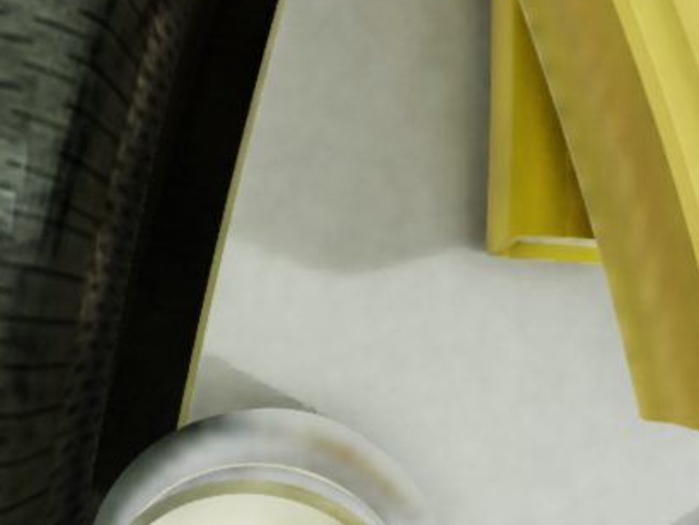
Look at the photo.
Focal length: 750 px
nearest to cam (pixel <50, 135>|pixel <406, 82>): Pixel <406, 82>
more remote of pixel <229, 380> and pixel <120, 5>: Pixel <120, 5>
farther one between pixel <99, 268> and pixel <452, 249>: Pixel <99, 268>
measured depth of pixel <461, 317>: 190 mm
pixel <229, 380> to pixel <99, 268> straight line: 158 mm
